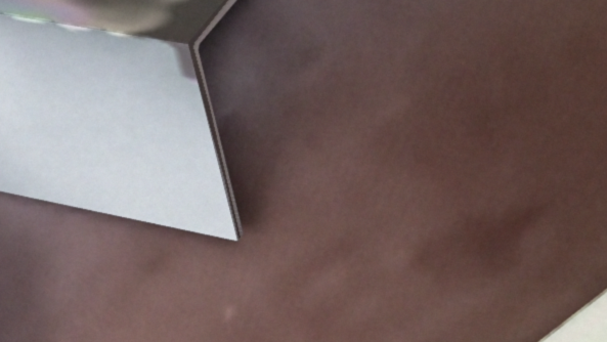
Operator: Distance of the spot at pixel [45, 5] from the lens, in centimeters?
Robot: 22.1
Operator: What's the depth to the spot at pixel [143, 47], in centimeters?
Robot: 21.2
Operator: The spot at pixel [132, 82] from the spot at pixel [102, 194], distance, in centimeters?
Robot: 2.7
